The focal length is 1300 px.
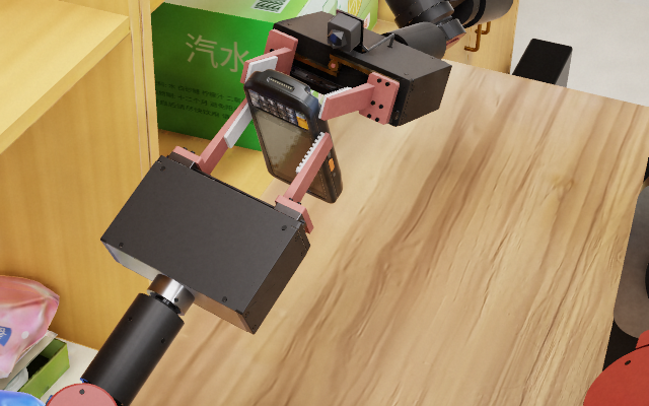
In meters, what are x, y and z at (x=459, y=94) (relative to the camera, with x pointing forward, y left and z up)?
(1.811, -0.189, 0.151)

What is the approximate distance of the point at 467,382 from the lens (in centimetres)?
136.4

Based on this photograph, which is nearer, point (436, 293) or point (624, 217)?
point (436, 293)

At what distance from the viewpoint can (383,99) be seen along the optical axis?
3.572 ft

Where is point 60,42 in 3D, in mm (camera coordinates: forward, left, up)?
(1128, 229, 140)

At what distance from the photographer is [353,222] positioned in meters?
1.575

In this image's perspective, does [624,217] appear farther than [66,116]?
Yes

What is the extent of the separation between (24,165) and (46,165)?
0.089 feet

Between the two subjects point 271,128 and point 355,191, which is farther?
point 355,191

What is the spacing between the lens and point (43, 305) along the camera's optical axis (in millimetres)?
1389

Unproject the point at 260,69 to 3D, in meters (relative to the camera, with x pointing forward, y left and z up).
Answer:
(1.078, 0.053, 0.111)

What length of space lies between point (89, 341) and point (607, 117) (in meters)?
0.776

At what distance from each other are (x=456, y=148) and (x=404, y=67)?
60.1 cm

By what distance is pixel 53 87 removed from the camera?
107.3cm

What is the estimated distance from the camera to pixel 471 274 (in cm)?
150.3

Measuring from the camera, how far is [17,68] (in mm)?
1092

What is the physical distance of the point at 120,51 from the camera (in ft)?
3.919

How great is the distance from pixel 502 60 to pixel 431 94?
181.5 centimetres

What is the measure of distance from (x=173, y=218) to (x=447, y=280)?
534 mm

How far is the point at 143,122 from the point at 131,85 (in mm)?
49

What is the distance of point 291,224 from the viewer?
101.4cm

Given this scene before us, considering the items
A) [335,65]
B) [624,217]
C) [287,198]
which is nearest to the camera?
[287,198]

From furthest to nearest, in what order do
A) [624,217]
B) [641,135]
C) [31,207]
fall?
[641,135], [624,217], [31,207]
